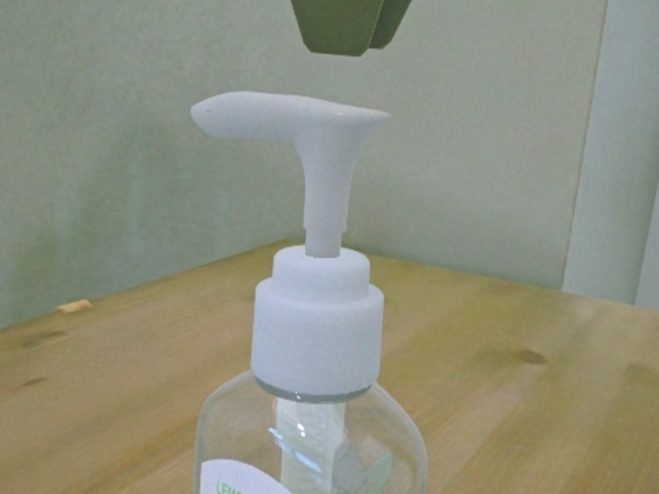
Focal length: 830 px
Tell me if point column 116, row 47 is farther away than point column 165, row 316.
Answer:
Yes.
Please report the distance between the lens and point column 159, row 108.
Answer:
About 94.8 centimetres.
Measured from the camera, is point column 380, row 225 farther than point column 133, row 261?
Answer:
No.
